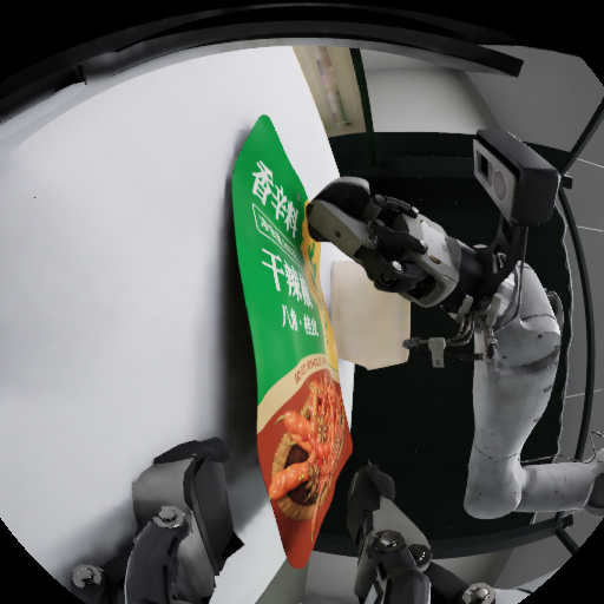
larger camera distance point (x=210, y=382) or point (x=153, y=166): point (x=210, y=382)
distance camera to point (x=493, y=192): 112 mm
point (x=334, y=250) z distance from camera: 337 mm
